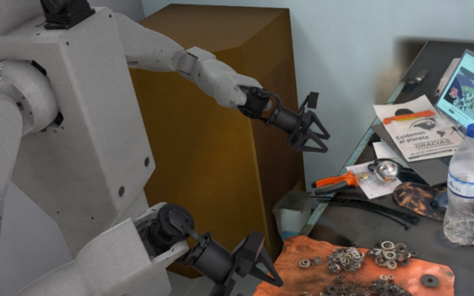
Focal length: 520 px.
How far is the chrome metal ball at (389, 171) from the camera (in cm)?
132.4
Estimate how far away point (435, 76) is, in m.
1.836
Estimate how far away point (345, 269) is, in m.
1.136
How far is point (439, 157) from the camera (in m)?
1.387
